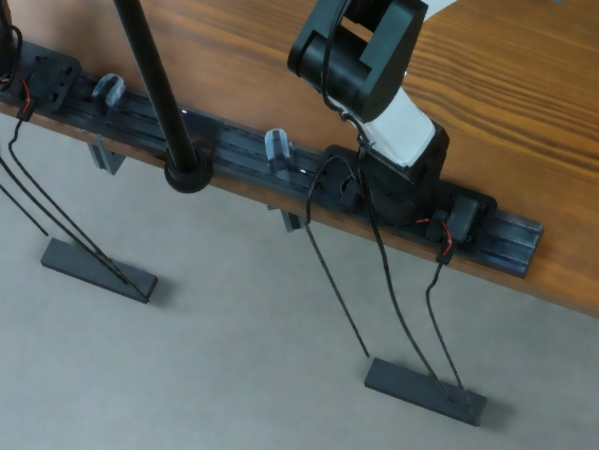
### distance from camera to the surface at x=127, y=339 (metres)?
3.45

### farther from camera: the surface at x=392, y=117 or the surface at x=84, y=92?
surface at x=84, y=92

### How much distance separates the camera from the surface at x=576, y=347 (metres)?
3.36

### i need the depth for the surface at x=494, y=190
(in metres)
2.63

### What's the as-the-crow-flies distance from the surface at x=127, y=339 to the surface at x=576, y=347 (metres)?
0.63

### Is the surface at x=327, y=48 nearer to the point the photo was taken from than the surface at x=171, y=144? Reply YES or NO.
YES.

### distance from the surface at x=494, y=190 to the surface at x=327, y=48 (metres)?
0.49

